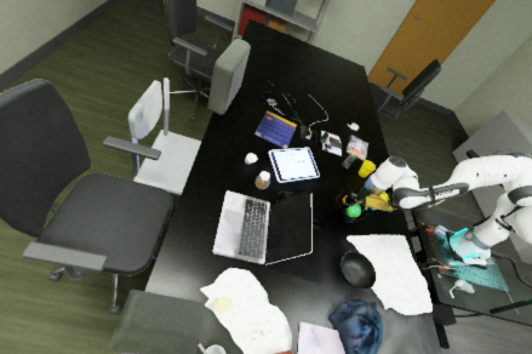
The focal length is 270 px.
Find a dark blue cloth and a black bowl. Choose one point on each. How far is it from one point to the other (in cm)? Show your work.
Dark blue cloth: pixel (360, 318), depth ≈ 97.8 cm
Black bowl: pixel (359, 263), depth ≈ 123.1 cm
Offset across the image ≈ 15.2 cm
Depth offset = 123.1 − 97.8 = 25.3 cm
Distance = √(offset across the image² + depth offset²) = √(15.2² + 25.3²) = 29.5 cm
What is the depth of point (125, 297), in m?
1.499
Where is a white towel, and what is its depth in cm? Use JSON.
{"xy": [400, 281], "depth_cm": 125.7}
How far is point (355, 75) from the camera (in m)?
2.518
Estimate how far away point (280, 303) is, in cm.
102.4
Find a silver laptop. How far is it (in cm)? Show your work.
Position in the image: (239, 239)
Edges: (218, 227), (312, 227)
Apparent size = 312 − 218 = 94 px
Actual size ≈ 38.9 cm
Depth = focal length × actual size ÷ apparent size = 270 × 38.9 ÷ 94 = 111.7 cm
